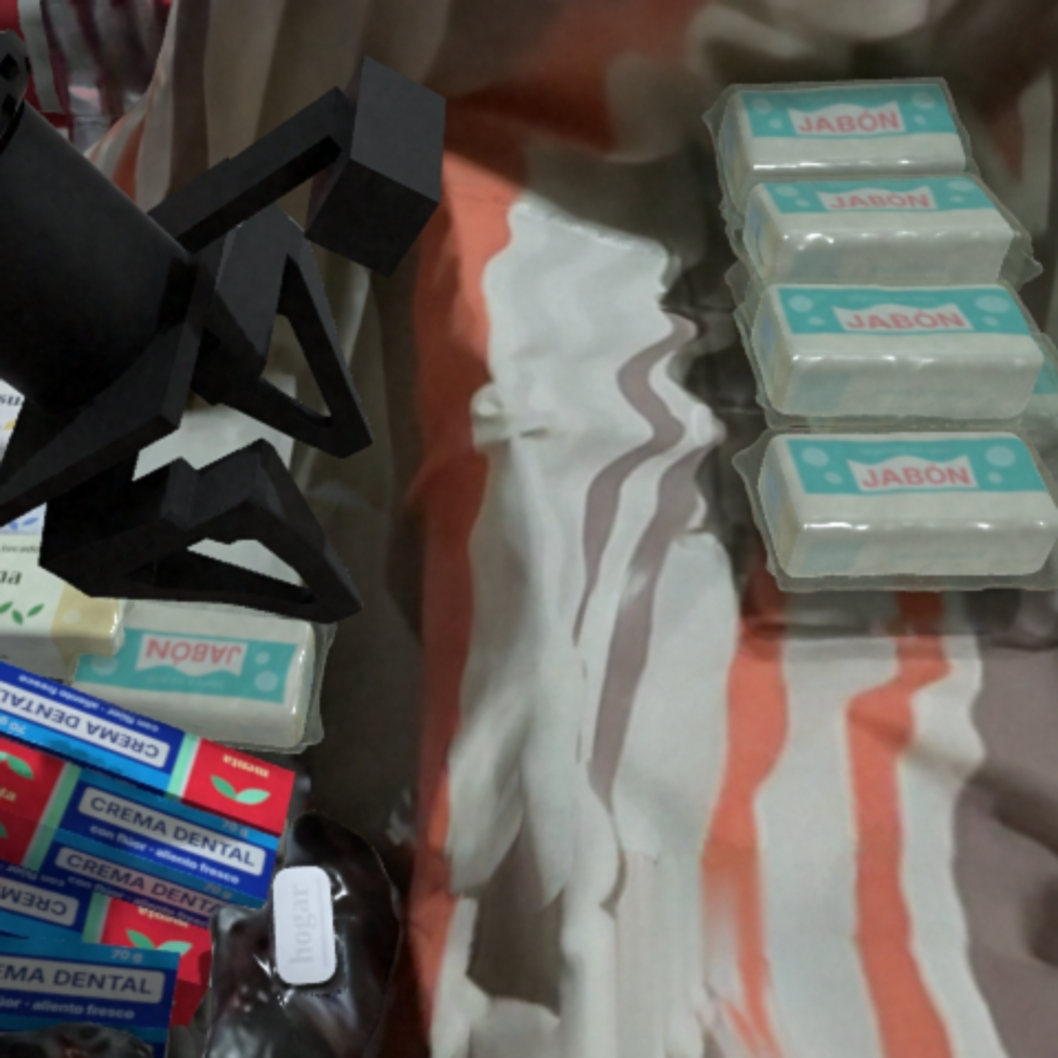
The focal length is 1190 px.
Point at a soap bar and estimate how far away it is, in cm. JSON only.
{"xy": [977, 382], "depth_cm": 46.1}
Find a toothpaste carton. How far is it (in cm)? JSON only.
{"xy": [104, 840], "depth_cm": 47.4}
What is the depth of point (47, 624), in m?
0.526
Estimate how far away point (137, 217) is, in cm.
29.8
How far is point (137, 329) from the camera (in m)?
0.293
